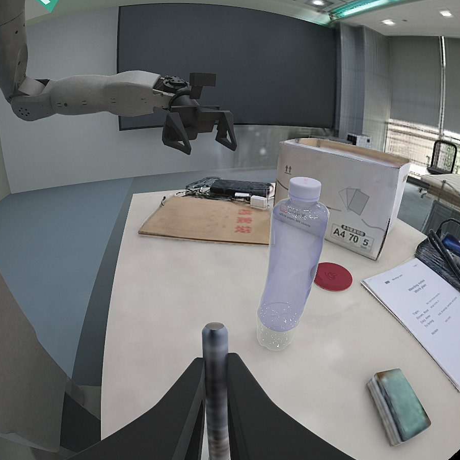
What is the forward (approach-axis) distance from the jaw tips to the lavender water bottle @ 284,287?
Approximately 156 mm.
What direction, left or right, puts the gripper in line with the green rectangular block?
From what I can see, right.
Robot self-check: advance 34 mm in gripper direction; still short of the green rectangular block? (Y/N)
Y
Estimate the vertical offset, in the gripper's own frame, from the end-effector axis to the green rectangular block.
That's 171 mm down, gripper frame.
